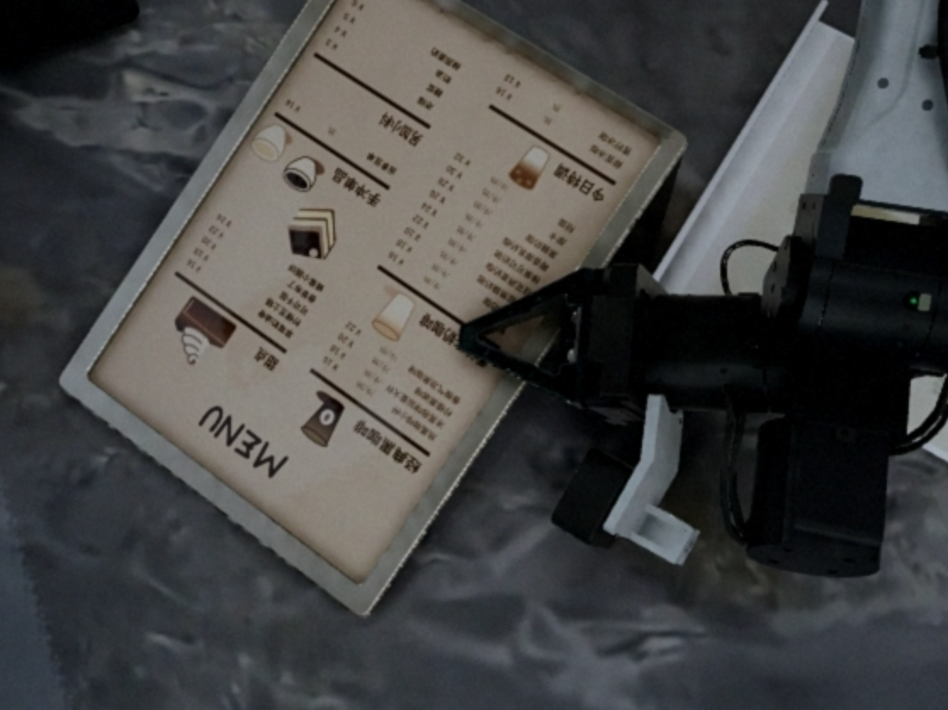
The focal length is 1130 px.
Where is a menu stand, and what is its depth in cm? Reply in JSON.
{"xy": [361, 437], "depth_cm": 60.3}
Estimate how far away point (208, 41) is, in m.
0.721
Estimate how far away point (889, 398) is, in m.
0.478
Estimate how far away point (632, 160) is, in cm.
58.8
